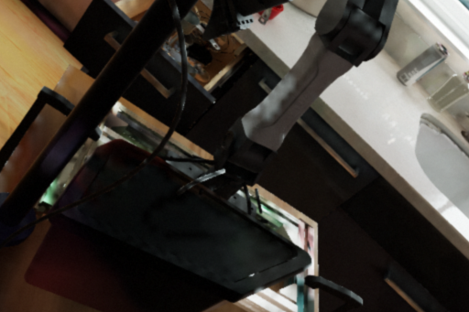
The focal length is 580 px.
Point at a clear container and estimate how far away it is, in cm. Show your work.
Pixel: (460, 85)
Endpoints: (449, 77), (462, 97)
Size in the image = √((462 - 449)² + (97 - 77)²) = 24 px
Actual size ≈ 7.4 cm
Depth = focal length × actual size / size in the image = 580 × 7.4 / 24 = 178.8 cm
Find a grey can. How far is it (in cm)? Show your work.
Pixel: (424, 61)
Endpoints: (400, 81), (445, 47)
Size in the image = √((445 - 400)² + (81 - 47)²) = 56 px
Actual size ≈ 16.3 cm
Depth = focal length × actual size / size in the image = 580 × 16.3 / 56 = 168.8 cm
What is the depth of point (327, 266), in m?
1.60
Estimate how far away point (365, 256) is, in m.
1.54
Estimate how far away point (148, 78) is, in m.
1.13
